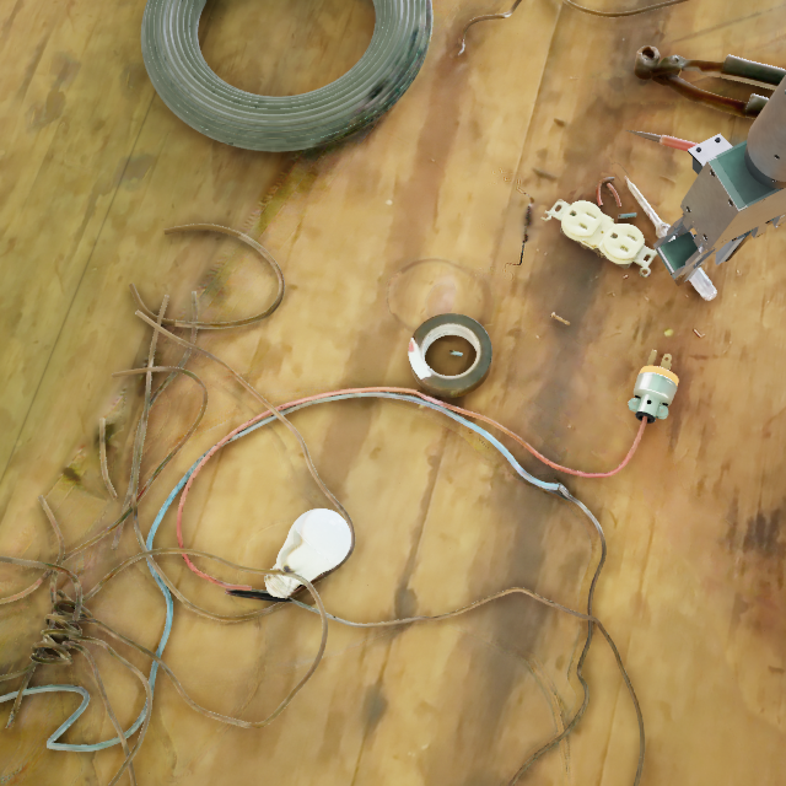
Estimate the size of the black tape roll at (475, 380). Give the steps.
Real size ≈ 7.0 cm
Edges: (450, 313), (450, 397)
Size in pixels = 397 - 313 = 84 px
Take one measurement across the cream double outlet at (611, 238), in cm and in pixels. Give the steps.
Real size ≈ 9.5 cm
Edges: (552, 206), (651, 260)
Size in pixels = √((651 - 552)² + (260 - 206)²) = 113 px
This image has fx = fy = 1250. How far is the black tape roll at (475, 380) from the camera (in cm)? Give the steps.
Depth = focal length · real size / size in pixels = 1250 · 7.0 / 84 = 104.2 cm
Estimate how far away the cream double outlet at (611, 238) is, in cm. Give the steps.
Depth = focal length · real size / size in pixels = 1250 · 9.5 / 113 = 105.1 cm
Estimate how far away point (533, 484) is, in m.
0.980
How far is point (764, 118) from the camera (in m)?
0.755
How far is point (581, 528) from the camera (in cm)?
96.4
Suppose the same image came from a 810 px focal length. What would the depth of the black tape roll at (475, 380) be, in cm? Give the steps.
Depth = focal length · real size / size in pixels = 810 · 7.0 / 84 = 67.5 cm
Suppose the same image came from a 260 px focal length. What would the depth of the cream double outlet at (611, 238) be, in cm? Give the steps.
Depth = focal length · real size / size in pixels = 260 · 9.5 / 113 = 21.9 cm
